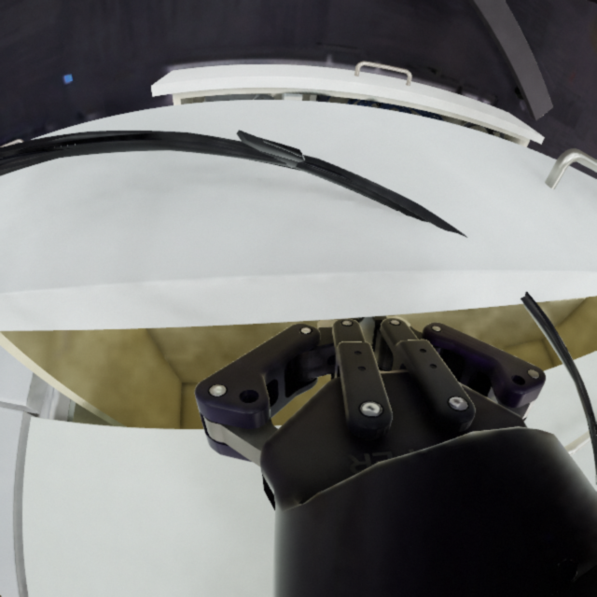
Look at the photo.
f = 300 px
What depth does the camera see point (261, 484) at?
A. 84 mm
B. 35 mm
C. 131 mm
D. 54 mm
C
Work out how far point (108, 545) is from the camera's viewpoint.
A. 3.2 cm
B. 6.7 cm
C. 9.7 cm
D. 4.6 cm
C
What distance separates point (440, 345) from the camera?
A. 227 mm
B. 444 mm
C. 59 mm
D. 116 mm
D
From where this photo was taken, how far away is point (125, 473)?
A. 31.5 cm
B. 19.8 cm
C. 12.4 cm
C
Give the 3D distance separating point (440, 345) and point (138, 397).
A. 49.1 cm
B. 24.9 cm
B
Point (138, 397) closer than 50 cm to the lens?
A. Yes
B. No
A
